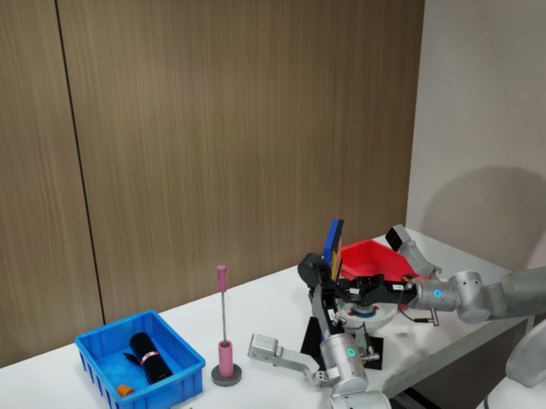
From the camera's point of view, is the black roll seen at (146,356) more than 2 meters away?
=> no
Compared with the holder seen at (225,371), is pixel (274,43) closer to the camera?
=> no
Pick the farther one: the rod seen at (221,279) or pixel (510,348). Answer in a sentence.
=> From the camera's viewpoint, the farther of the rod seen at (221,279) and pixel (510,348) is pixel (510,348).
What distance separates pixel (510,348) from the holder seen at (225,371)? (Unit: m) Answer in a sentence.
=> From pixel (510,348) to the holder seen at (225,371) it is 0.93 meters.
